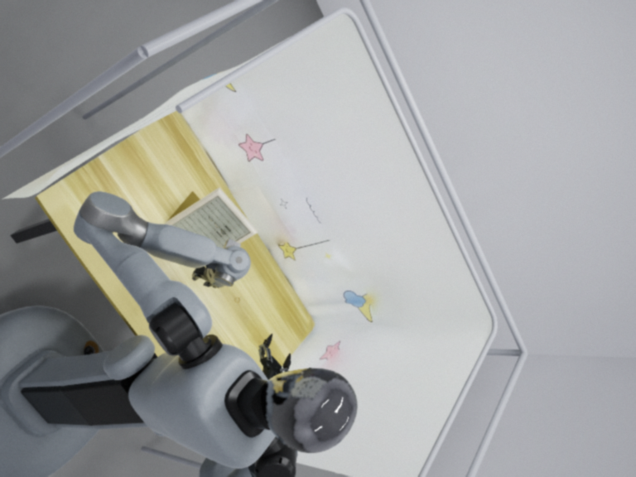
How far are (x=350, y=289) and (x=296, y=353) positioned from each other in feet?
1.163

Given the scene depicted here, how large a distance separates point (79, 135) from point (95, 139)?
0.070m

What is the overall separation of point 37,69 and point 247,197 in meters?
1.119

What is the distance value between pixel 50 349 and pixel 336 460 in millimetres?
1109

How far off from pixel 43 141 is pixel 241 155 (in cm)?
96.4

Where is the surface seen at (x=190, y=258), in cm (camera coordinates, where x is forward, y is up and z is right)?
(141.8, -5.1, -32.0)

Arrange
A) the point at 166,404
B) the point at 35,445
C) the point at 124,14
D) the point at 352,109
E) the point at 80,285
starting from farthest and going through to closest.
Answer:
the point at 124,14 → the point at 80,285 → the point at 35,445 → the point at 352,109 → the point at 166,404

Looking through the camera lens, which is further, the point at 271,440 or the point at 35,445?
the point at 35,445

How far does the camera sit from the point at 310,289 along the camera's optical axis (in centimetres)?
211.2

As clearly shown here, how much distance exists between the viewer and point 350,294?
2.073 m

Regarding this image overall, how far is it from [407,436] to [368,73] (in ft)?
3.190

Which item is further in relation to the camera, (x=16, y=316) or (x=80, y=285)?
(x=80, y=285)

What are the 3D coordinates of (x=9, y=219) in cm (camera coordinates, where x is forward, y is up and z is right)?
(221.0, 7.6, -121.2)

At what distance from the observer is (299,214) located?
6.417 feet

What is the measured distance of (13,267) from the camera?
7.220ft

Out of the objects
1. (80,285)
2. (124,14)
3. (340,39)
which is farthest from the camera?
(124,14)

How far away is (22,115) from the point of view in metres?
2.288

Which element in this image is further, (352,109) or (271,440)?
(352,109)

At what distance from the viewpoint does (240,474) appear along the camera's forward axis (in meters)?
1.388

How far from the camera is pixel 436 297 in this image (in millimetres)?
1817

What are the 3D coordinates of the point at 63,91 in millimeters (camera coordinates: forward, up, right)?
(2417, 632, -1094)

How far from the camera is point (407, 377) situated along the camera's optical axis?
1.724 m

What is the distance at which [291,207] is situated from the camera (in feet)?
6.419
